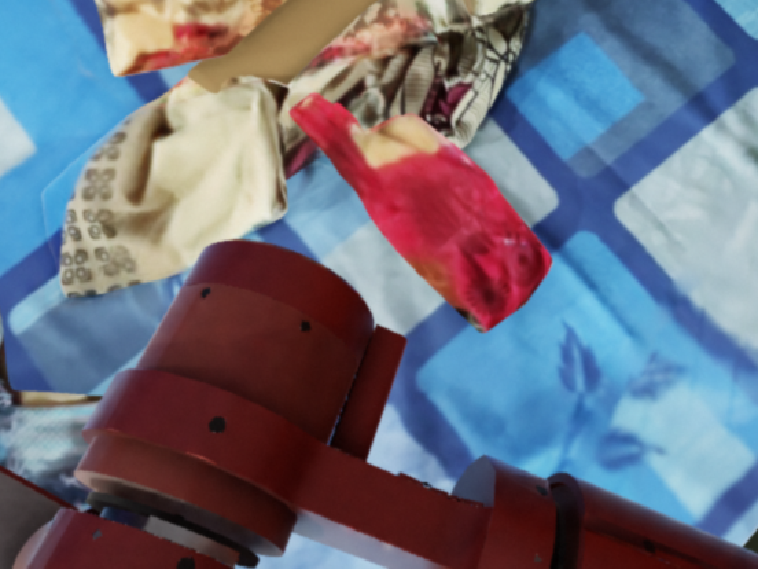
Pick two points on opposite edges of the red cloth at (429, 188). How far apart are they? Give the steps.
True size ~ 8.5 cm
Opposite edges: (379, 230), (468, 156)
Apparent size = sqrt((468 - 379)**2 + (230 - 156)**2) = 116 px
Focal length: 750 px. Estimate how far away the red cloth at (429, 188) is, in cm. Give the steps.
Distance = focal length * true size / apparent size = 750 * 8.5 / 116 = 55.0 cm
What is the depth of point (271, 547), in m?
0.20
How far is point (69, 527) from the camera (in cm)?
17.8
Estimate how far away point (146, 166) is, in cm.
56.4
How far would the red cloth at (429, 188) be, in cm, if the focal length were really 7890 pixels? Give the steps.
Distance = focal length * true size / apparent size = 7890 * 8.5 / 116 = 578.1 cm
